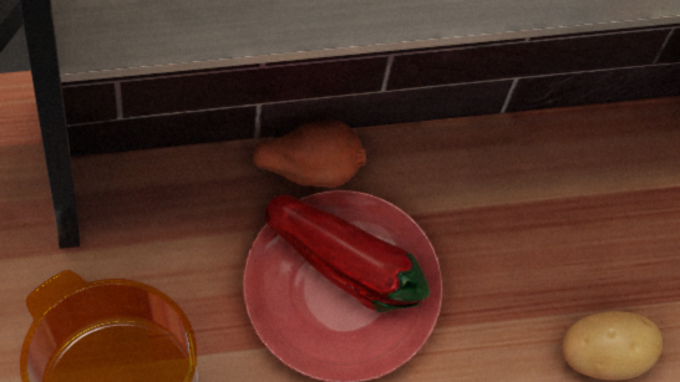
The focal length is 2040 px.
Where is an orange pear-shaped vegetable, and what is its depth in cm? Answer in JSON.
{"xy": [309, 146], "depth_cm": 98.5}
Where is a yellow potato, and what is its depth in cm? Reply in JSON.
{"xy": [620, 339], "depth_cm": 97.8}
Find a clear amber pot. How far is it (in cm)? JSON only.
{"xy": [120, 381], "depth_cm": 97.1}
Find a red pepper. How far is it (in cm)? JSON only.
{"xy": [400, 305], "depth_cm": 98.7}
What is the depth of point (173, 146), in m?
1.01
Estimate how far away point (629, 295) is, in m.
1.02
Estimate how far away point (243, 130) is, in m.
1.00
